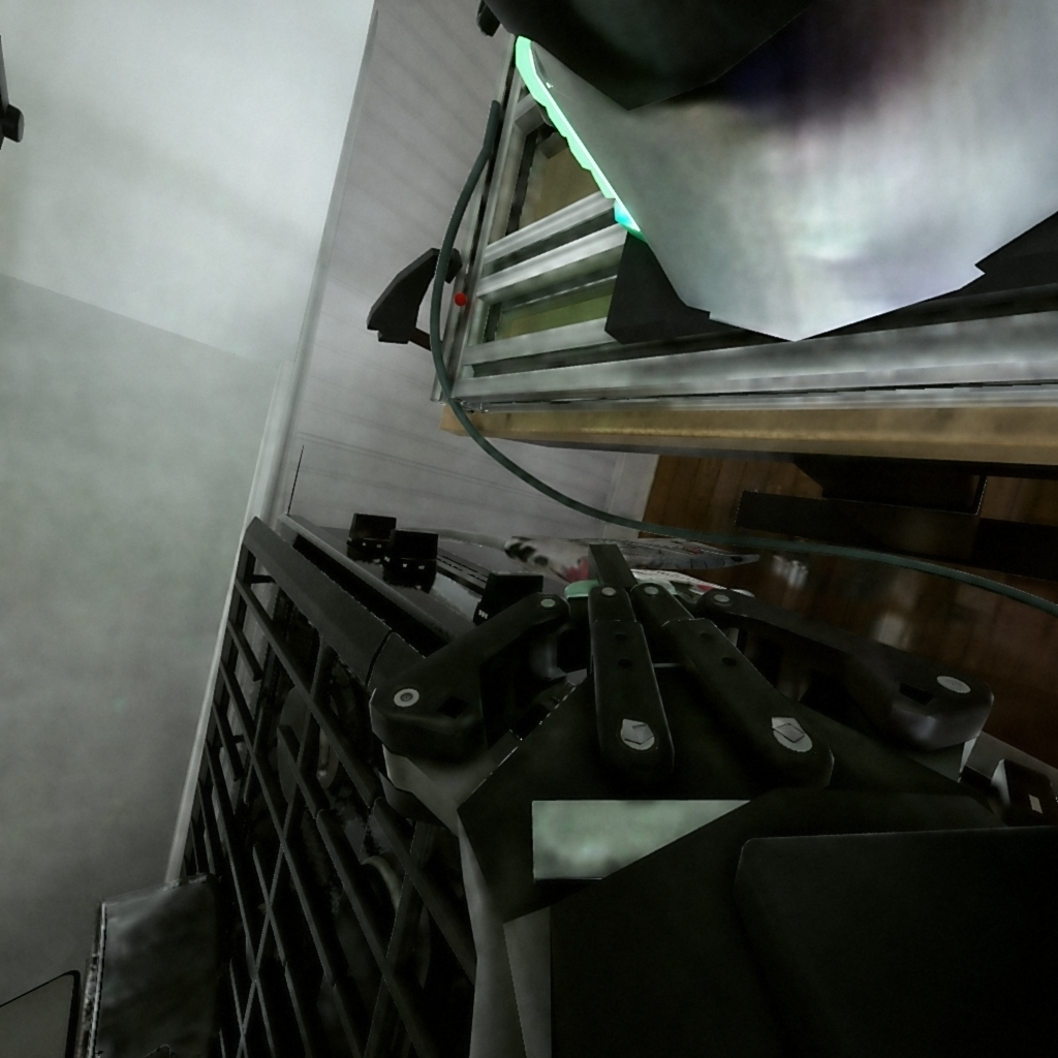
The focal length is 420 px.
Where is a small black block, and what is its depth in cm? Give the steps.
Position in the image: (406, 559)
Opposite edges: (386, 551), (436, 555)
Span in pixels = √((436 - 386)² + (555 - 551)²) = 50 px
Actual span ≈ 4.9 cm
Depth = focal length · actual span / span in pixels = 420 · 4.9 / 50 = 41.2 cm
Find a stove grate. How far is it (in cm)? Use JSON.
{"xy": [342, 627], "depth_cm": 27.1}
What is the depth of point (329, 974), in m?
0.226
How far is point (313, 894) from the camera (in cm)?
26.2
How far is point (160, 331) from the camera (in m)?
0.478
